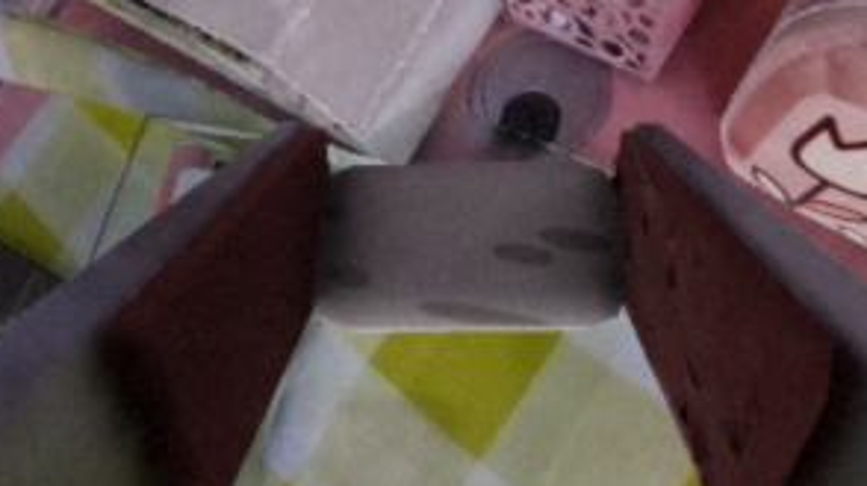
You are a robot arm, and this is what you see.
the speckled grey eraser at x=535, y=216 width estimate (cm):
2.3
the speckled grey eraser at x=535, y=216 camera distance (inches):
2.6
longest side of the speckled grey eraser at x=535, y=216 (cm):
4.0
